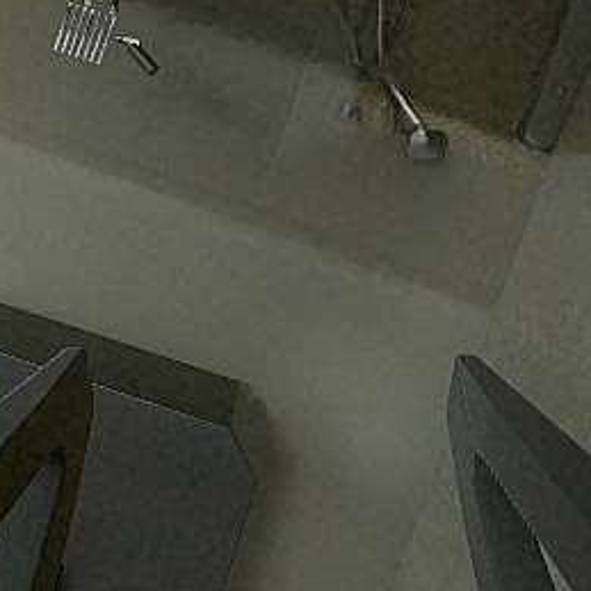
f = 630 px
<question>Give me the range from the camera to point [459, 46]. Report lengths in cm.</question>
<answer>111.9 cm</answer>
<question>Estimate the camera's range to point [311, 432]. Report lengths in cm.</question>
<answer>125.3 cm</answer>
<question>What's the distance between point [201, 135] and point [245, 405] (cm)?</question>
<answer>48.2 cm</answer>
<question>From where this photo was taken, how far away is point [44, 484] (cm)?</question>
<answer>10.0 cm</answer>
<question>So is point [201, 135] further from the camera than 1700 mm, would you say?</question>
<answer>nope</answer>
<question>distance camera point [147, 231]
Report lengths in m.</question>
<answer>1.169 m</answer>
